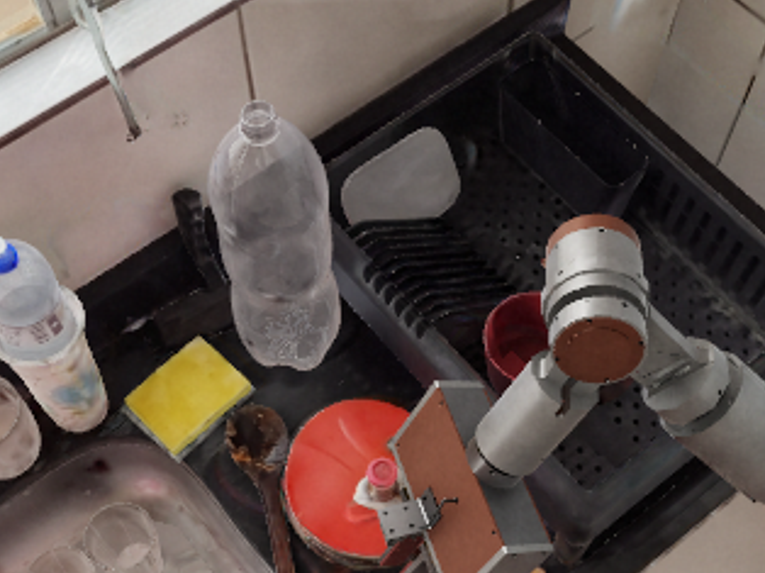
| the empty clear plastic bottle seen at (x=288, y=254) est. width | 10.0 cm |
